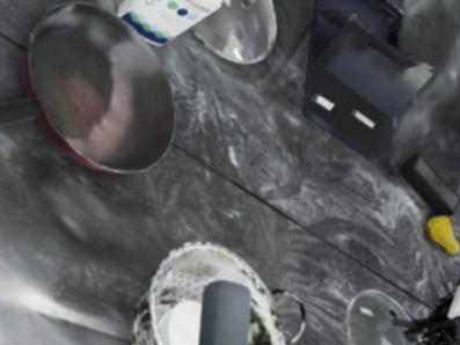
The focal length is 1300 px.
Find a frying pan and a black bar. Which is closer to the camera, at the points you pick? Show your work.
Frying pan: pixel (74, 92), depth: about 189.0 cm
Black bar: pixel (430, 176), depth: about 233.2 cm
Depths: 189.0 < 233.2
Answer: frying pan
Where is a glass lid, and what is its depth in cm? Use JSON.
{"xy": [382, 340], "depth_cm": 187.9}
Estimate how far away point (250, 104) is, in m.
2.13
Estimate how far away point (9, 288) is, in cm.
170.5
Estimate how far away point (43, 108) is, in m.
1.84
